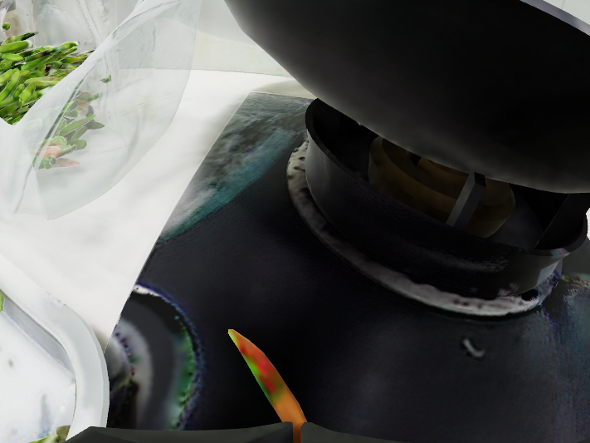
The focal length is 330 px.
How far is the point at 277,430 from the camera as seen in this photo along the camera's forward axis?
0.06 meters

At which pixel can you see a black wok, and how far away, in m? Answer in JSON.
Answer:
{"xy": [491, 64], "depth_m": 0.056}

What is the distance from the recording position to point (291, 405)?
95mm

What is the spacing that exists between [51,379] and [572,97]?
181 millimetres

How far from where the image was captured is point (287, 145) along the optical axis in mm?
243

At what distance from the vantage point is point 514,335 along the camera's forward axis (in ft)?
0.42

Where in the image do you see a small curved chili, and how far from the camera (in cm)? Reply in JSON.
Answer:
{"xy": [272, 391], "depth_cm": 9.8}

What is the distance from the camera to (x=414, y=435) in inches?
3.68

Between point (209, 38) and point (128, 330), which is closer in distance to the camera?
point (128, 330)

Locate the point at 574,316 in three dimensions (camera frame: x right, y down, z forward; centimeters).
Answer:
(16.6, 5.4, 13.9)

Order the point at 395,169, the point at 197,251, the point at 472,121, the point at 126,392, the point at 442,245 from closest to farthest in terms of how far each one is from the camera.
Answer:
the point at 472,121 < the point at 126,392 < the point at 442,245 < the point at 197,251 < the point at 395,169

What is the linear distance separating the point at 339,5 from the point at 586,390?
0.19 meters

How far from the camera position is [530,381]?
0.11 metres

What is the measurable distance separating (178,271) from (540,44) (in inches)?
5.93

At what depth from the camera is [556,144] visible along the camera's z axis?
0.07 m

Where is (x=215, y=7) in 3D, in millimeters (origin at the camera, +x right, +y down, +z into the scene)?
(-103, -266, 341)

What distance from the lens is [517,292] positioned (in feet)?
0.46

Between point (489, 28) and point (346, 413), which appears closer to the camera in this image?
point (489, 28)
